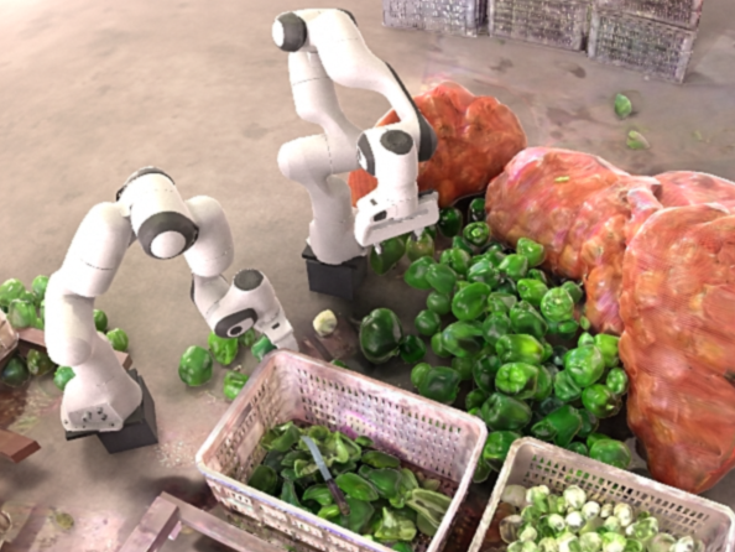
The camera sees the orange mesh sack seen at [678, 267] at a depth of 1.40 m.
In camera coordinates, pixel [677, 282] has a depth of 1.39 m.
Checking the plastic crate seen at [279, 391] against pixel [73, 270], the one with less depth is pixel [73, 270].
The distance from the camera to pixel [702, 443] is 1.41 m.
